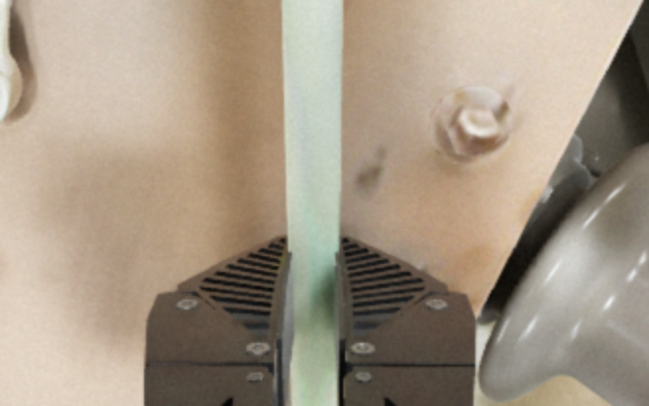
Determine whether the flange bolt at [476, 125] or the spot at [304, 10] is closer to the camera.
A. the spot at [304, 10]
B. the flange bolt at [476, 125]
A. the spot at [304, 10]
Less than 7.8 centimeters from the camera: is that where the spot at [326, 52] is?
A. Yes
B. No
B. No
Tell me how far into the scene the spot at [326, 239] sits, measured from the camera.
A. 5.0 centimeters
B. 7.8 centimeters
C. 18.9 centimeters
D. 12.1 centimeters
C. 18.9 centimeters
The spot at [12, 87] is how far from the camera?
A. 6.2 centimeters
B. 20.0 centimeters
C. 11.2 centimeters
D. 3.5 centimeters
B. 20.0 centimeters
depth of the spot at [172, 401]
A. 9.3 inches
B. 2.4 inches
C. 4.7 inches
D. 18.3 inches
C. 4.7 inches
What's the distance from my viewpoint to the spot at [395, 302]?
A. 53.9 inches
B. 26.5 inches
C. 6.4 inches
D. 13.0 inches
C. 6.4 inches
